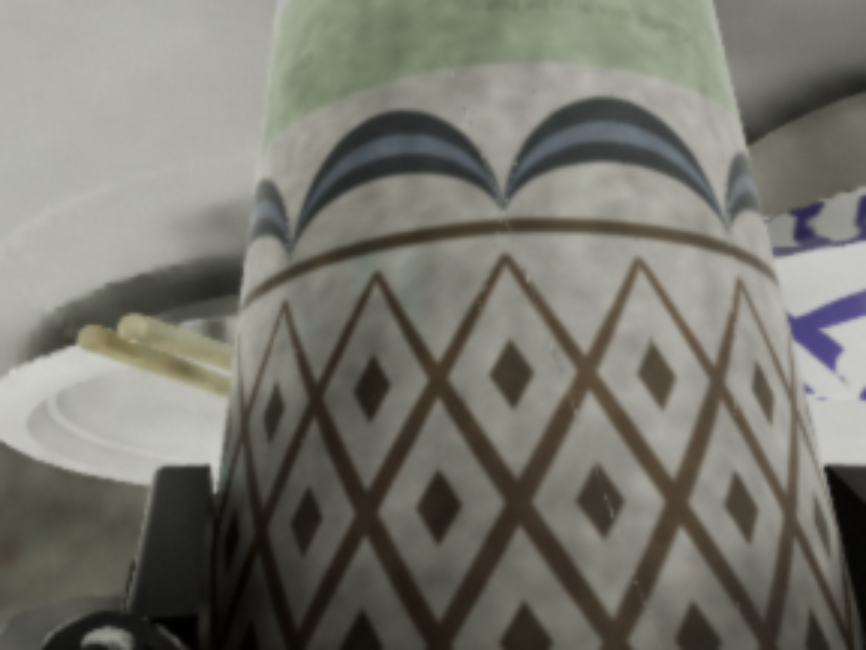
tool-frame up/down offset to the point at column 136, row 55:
up: 0.050 m
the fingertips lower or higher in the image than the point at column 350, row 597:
higher
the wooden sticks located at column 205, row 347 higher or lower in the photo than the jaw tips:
higher
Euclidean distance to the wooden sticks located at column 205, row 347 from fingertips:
0.120 m
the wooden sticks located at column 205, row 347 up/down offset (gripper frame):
down: 0.016 m
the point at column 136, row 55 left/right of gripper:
left
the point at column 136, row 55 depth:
0.211 m
